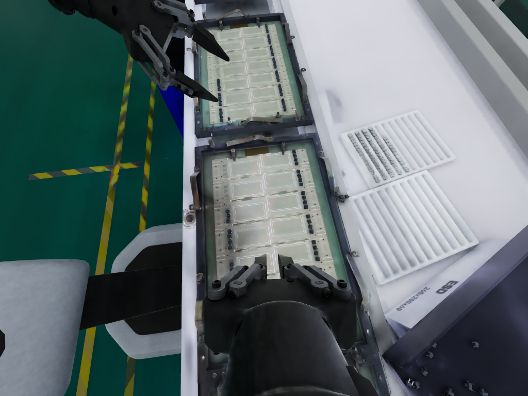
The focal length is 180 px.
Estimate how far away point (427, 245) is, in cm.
33.5
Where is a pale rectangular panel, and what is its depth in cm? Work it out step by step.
Location: (294, 203)
Edges: (214, 219), (321, 214)
Apparent span = √((321 - 214)² + (219 - 214)²) = 107 px
Real span ≈ 18.7 cm
Depth = focal length · real span / apparent span = 180 · 18.7 / 107 = 31.5 cm
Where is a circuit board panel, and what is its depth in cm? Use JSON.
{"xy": [217, 113], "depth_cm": 38.3}
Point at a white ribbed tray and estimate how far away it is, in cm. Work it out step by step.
Location: (417, 218)
Edges: (393, 181), (428, 264)
Apparent span = √((428 - 393)² + (264 - 181)²) = 90 px
Real span ≈ 16.9 cm
Depth = focal length · real span / apparent span = 180 · 16.9 / 90 = 33.8 cm
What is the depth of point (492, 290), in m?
0.262
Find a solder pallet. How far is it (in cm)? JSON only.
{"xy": [223, 129], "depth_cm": 35.8}
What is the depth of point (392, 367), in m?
0.230
